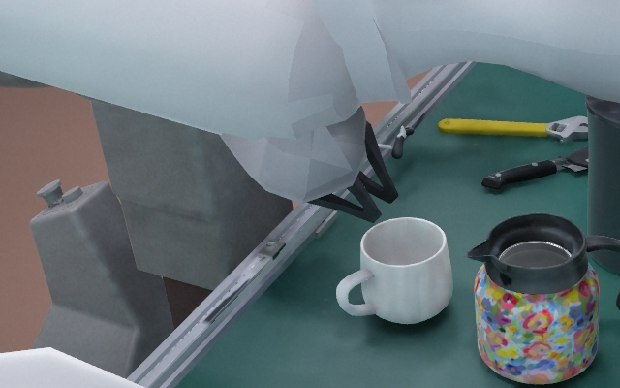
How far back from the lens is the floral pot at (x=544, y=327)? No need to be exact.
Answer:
It's about 1.0 m away.
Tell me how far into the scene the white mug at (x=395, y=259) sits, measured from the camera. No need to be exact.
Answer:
Approximately 1.2 m.
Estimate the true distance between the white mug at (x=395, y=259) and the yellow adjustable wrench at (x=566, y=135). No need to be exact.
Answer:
It's about 0.3 m.
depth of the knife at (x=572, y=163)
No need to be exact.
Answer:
The camera is 1.4 m from the knife at (x=572, y=163).
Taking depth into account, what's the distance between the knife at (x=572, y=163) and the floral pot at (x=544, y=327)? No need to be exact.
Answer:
Straight line: 0.4 m.
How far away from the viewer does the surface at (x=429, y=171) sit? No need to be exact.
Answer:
The surface at (x=429, y=171) sits about 1.4 m away.
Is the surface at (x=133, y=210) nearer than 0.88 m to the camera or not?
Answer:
No
